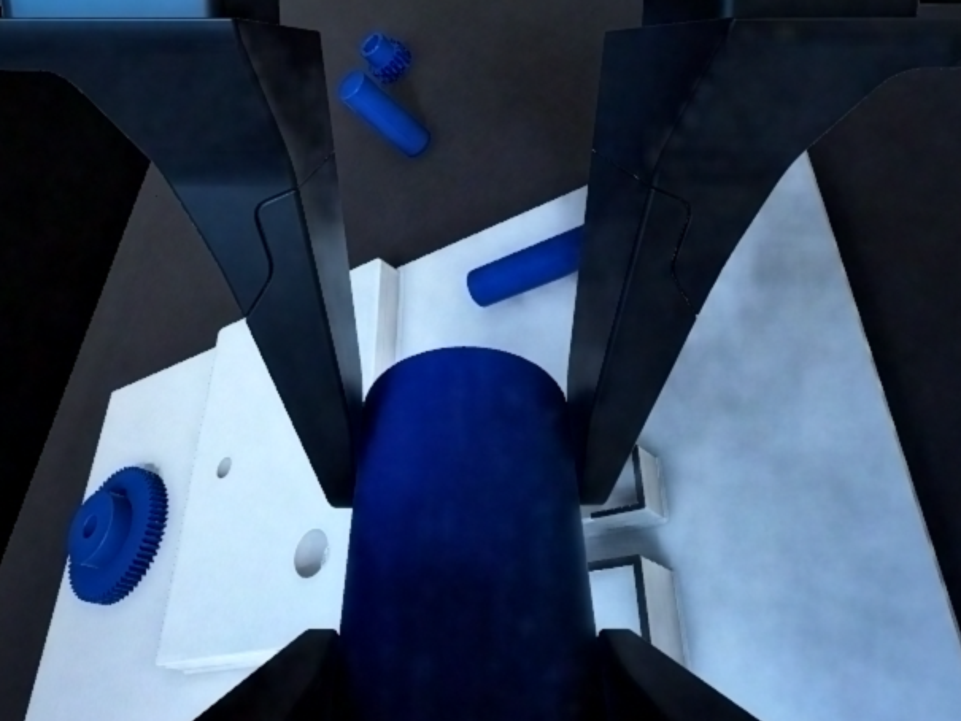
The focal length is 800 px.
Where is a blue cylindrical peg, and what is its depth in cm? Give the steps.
Position in the image: (415, 140)
Endpoints: (344, 78), (424, 150)
Size in the image = √((424 − 344)² + (150 − 78)²) = 108 px
Actual size ≈ 5.1 cm
Distance from the camera = focal length × actual size / size in the image = 800 × 5.1 / 108 = 37.8 cm
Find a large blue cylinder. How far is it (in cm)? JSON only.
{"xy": [502, 717], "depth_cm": 8.3}
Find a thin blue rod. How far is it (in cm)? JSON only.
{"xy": [539, 258], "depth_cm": 28.1}
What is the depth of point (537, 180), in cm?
33.1
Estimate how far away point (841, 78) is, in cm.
8.4
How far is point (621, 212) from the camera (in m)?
0.109
